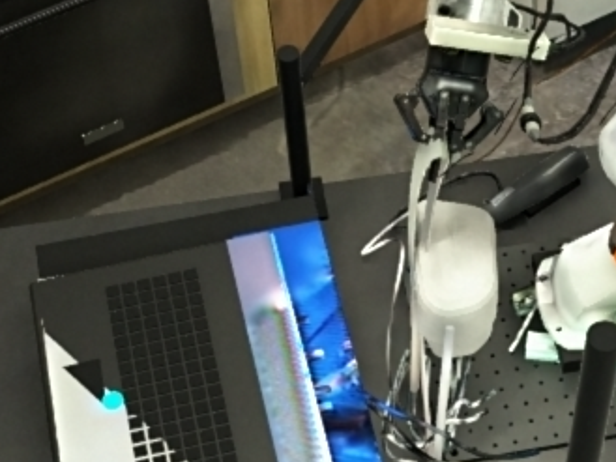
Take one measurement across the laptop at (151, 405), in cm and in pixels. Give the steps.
Real size ≈ 30.0 cm
Edges: (48, 427), (308, 372)
Apparent size = √((308 − 48)² + (427 − 372)²) = 266 px
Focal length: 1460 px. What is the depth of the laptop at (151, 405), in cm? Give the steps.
Depth = focal length × real size ÷ apparent size = 1460 × 30.0 ÷ 266 = 164.7 cm
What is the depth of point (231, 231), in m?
1.86
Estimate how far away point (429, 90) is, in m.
1.67
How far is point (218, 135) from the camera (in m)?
3.06
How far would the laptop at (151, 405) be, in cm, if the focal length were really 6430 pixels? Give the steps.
Depth = focal length × real size ÷ apparent size = 6430 × 30.0 ÷ 266 = 725.2 cm
